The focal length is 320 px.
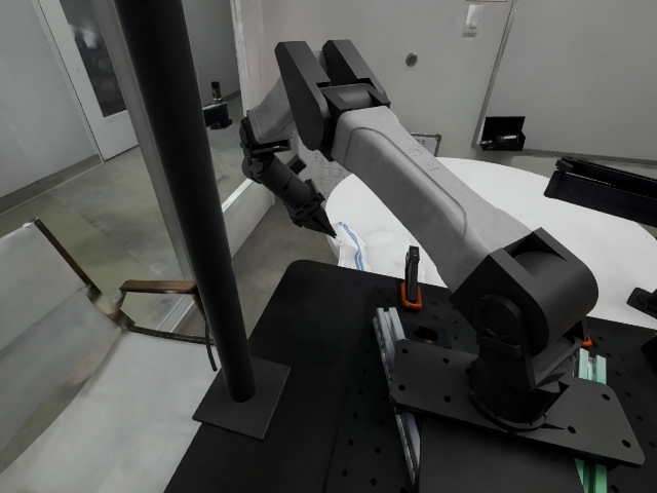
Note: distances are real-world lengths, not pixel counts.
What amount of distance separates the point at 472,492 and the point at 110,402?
846 mm

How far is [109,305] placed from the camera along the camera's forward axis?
0.870 m

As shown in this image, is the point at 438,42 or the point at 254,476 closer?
the point at 254,476

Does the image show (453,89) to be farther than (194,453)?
Yes

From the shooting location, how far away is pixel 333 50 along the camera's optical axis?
1.234 ft

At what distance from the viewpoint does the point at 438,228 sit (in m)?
0.264

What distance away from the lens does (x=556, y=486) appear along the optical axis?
257 millimetres

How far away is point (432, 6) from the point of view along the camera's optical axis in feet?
5.199

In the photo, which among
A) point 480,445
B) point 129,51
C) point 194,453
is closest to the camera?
point 129,51

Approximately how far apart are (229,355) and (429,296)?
11.81 inches

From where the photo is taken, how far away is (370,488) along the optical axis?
27.3 cm

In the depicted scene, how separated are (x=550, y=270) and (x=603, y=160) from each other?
2.164 m

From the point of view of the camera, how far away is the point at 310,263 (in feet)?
1.700

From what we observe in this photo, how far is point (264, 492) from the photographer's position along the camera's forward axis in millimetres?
278

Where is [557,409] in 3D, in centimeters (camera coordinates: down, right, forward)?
(14.2, 20.1, 28.3)

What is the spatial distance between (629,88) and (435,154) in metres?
0.939

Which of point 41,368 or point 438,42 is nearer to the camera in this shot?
point 41,368

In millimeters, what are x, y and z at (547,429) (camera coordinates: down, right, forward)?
(152, 182, 269)

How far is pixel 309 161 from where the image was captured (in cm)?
216.4

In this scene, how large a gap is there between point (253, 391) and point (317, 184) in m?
1.994

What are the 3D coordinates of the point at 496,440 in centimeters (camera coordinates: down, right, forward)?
(16.9, 14.7, 28.3)

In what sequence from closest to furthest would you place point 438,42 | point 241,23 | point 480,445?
point 480,445, point 241,23, point 438,42

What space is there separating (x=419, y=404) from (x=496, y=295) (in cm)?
12.5
